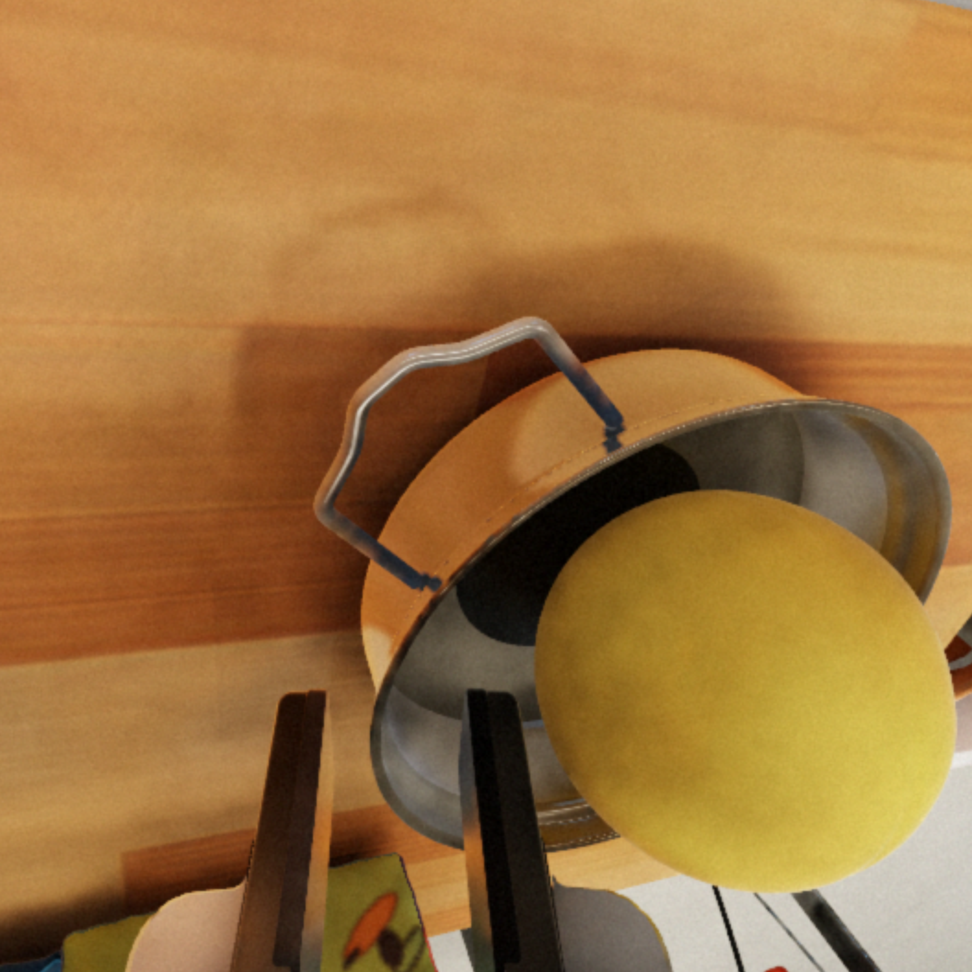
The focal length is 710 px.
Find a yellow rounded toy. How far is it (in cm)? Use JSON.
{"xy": [746, 740], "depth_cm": 8.9}
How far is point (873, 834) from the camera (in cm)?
9.0
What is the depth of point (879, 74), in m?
0.100
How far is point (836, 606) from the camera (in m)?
0.092
